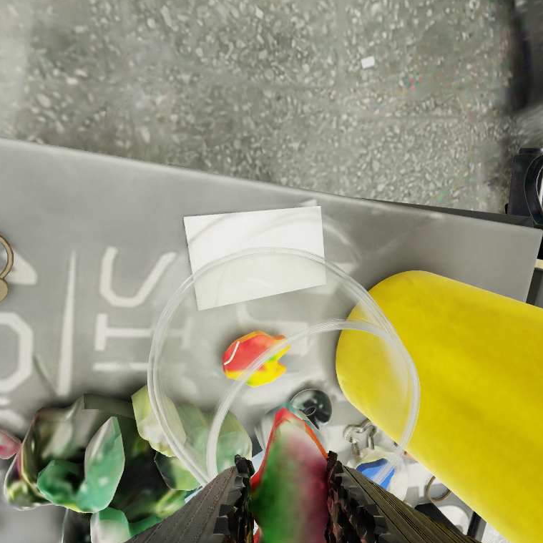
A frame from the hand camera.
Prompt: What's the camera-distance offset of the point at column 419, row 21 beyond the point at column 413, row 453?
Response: about 0.431 m

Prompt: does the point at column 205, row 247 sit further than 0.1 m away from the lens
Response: yes

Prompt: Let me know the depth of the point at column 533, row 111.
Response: about 0.731 m

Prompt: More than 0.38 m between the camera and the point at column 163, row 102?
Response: yes

